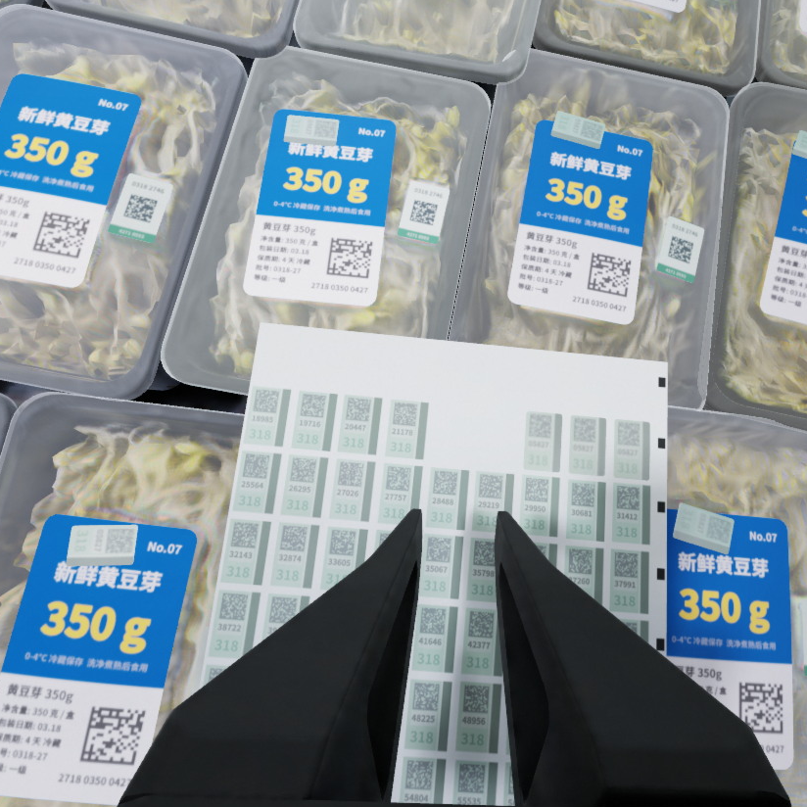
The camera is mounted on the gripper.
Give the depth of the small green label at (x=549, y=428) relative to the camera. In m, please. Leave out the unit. 0.166
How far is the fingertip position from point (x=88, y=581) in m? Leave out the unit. 0.152
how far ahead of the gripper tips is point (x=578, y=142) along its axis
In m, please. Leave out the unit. 0.155
